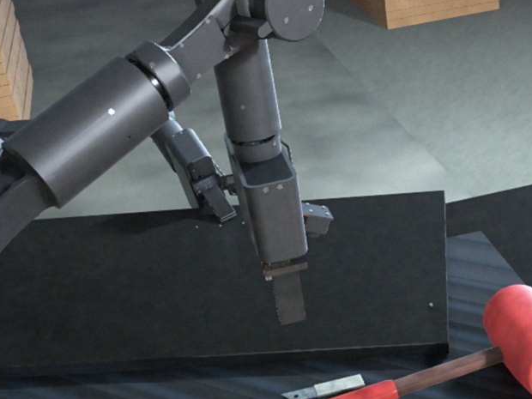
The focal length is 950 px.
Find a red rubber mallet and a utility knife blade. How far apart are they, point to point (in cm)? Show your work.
Red rubber mallet: at (530, 346), depth ≈ 88.7 cm
Utility knife blade: at (320, 389), depth ≈ 96.5 cm
Difference across the image ≈ 20.9 cm
Depth difference = 96.5 - 88.7 = 7.8 cm
Straight-line distance = √(difference across the image² + depth difference²) = √(20.9² + 7.8²) = 22.3 cm
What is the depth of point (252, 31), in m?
0.70
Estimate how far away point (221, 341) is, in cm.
103.8
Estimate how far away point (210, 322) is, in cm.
107.9
